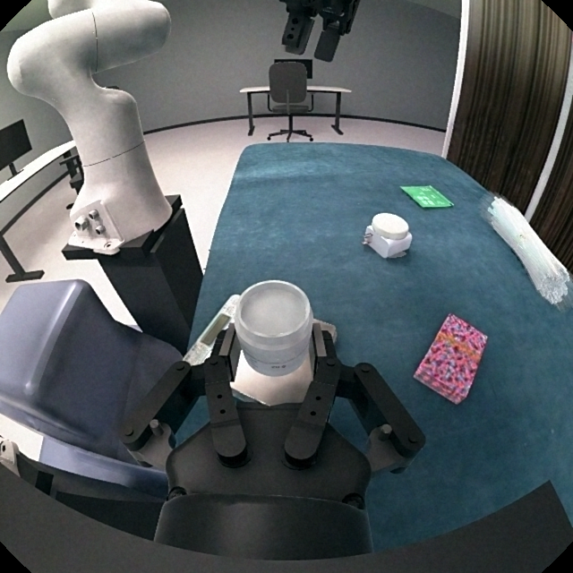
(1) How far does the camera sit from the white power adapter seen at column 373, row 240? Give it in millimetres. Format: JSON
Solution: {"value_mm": 365}
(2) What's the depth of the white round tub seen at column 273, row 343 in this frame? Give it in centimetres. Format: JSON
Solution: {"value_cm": 14.5}
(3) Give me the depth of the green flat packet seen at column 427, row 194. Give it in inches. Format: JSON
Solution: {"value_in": 19.9}
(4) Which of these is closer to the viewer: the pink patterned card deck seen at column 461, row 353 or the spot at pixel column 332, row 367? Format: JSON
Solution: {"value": "spot at pixel column 332, row 367"}
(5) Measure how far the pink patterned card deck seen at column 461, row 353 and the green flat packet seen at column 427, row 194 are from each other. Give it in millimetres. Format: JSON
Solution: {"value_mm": 409}
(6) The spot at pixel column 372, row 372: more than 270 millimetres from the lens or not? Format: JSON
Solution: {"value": false}
